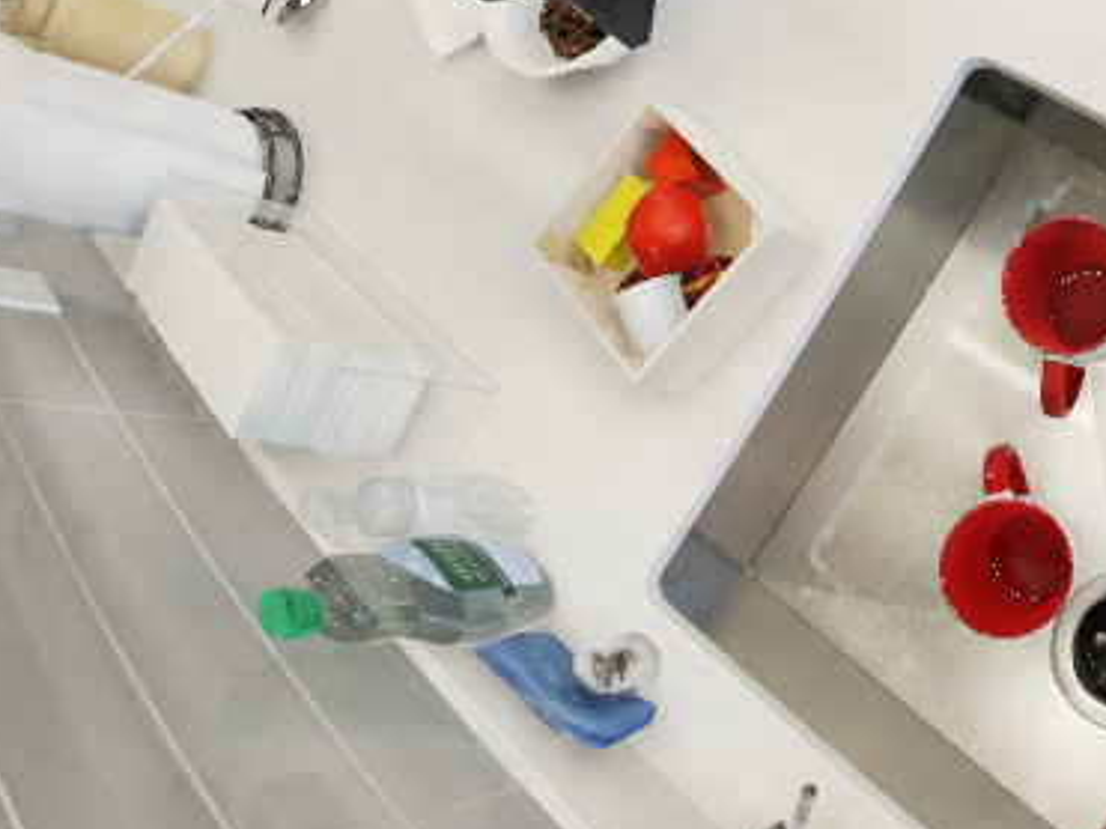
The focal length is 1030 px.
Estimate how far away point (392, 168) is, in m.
0.862
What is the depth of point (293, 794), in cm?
48.6
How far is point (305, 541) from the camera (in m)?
0.714
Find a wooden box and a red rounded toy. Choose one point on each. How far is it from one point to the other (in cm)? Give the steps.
Wooden box: pixel (737, 305), depth ≈ 63.1 cm
Red rounded toy: pixel (678, 225), depth ≈ 63.1 cm
Gap in the image plane ≈ 6.2 cm
Depth gap = 63.1 - 63.1 = 0.0 cm
Distance = √(gap in the image plane² + depth gap²) = √(6.2² + 0.0²) = 6.2 cm
